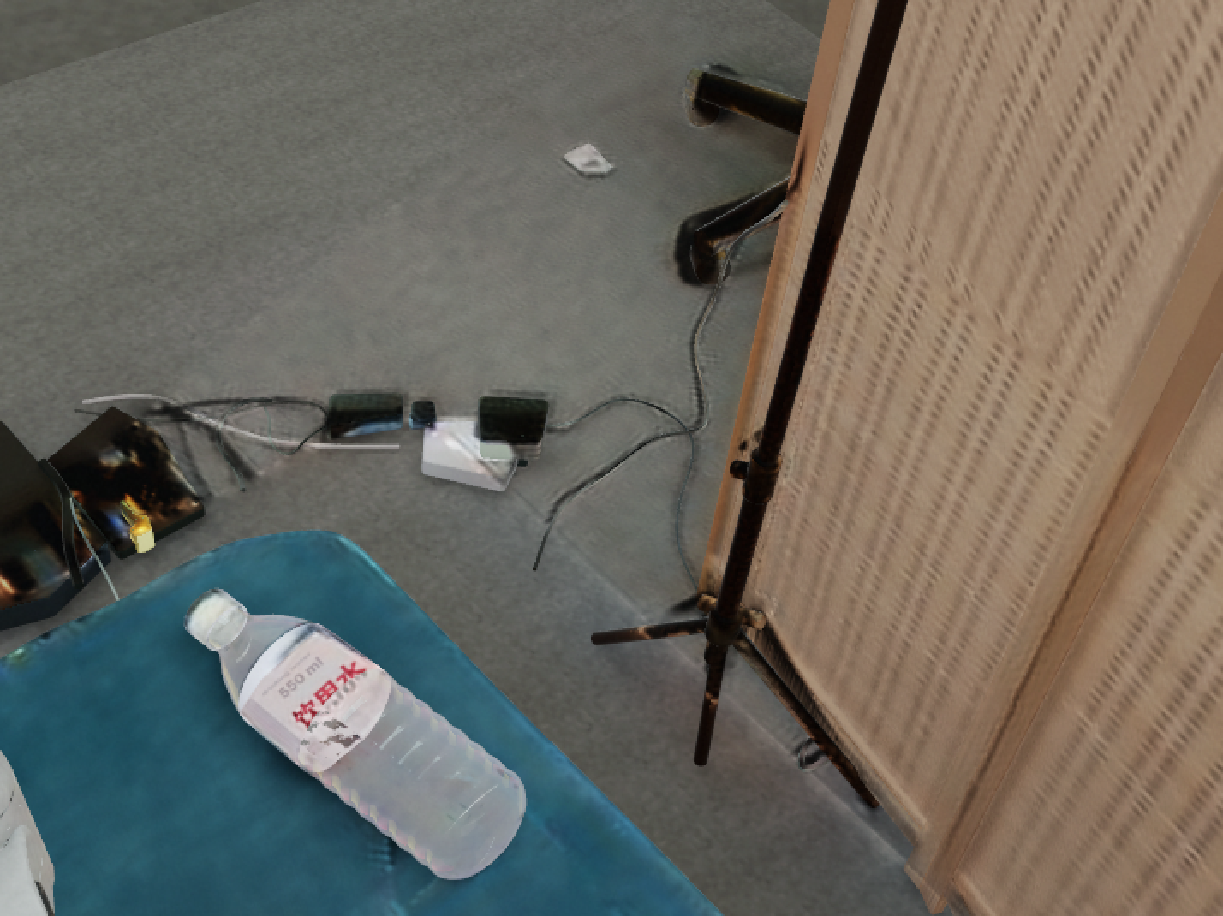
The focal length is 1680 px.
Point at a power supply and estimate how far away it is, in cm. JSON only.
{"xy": [345, 423], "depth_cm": 213.8}
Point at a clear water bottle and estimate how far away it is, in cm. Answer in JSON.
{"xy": [446, 795], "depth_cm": 90.9}
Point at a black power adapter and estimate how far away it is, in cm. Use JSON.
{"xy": [530, 418], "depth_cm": 213.9}
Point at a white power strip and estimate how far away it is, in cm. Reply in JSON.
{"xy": [453, 456], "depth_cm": 213.0}
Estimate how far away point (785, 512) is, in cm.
182.4
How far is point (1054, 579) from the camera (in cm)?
147.3
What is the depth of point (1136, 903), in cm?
145.3
